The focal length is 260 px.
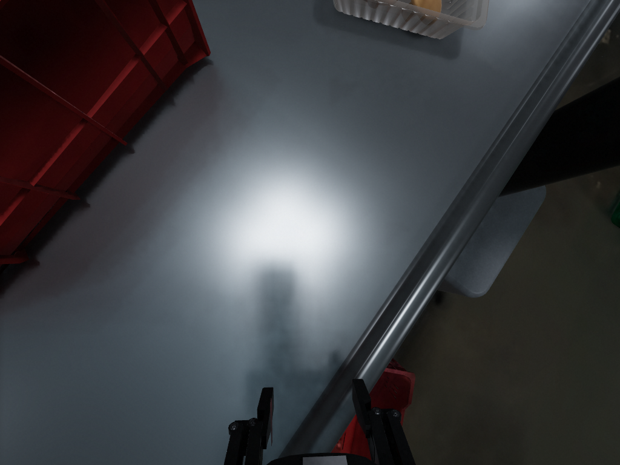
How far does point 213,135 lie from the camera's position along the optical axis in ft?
0.846

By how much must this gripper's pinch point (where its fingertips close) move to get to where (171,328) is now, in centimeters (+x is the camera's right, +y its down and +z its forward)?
(-12.8, -2.3, 6.1)

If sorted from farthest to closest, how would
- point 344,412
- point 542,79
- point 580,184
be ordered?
point 580,184, point 542,79, point 344,412

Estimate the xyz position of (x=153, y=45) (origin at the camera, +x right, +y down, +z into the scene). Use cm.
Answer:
(-12.3, -14.6, 20.5)

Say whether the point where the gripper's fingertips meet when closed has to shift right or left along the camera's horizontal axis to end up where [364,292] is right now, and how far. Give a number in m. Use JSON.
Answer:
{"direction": "right", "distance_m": 0.052}

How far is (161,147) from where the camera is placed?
251 mm

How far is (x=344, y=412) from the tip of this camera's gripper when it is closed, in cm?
7.6

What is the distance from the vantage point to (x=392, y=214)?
0.890ft

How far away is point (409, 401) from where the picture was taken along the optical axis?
0.695 m

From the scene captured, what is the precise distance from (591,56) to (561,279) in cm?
107.8

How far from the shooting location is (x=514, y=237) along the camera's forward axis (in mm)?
836

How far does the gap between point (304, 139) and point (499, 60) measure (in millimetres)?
248

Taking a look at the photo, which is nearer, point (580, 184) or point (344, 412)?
point (344, 412)

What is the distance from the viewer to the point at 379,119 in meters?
0.279

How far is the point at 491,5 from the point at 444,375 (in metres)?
1.155

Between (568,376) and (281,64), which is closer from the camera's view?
(281,64)

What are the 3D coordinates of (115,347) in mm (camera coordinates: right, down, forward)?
(-173, 102, 232)

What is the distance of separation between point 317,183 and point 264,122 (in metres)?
0.082

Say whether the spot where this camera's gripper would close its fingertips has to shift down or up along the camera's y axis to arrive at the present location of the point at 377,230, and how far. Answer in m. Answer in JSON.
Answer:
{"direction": "up", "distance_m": 0.112}

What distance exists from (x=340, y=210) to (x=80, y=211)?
0.242m

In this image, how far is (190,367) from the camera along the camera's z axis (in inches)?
9.36

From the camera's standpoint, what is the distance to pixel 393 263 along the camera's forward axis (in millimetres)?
267

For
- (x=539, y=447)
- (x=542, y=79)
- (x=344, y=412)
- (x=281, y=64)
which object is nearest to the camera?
(x=344, y=412)

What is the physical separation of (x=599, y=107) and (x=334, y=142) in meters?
0.426

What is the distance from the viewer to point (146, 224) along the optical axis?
24.4 cm

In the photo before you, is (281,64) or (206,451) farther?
(281,64)

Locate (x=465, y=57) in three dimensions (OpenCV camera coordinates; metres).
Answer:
(0.177, -0.199, 0.297)
